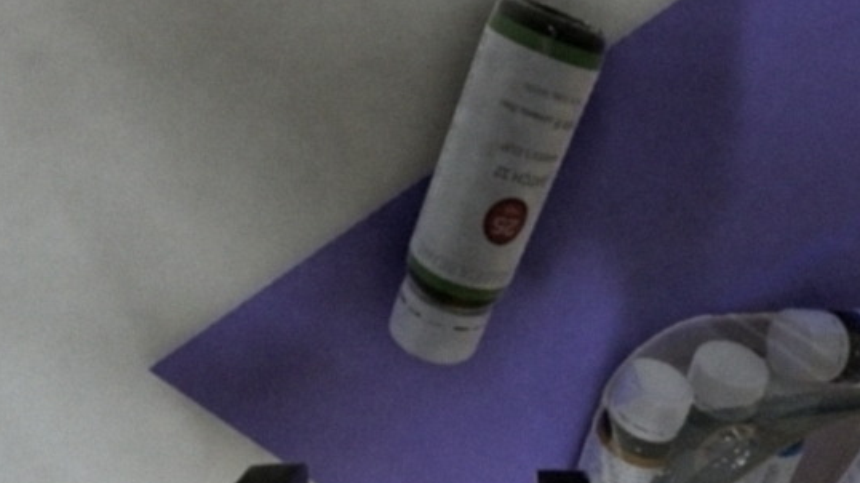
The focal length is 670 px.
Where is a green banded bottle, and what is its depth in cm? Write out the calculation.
Position in the image: (494, 163)
Edge pixels: (419, 358), (557, 11)
Span in the image = sqrt((557 - 419)^2 + (358 - 11)^2) = 373 px
Physical span: about 7.9 cm
Depth = focal length * physical span / span in the image = 670 * 7.9 / 373 = 14.2 cm
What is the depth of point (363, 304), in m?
0.16
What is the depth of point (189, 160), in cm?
13.6
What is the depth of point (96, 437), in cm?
16.1
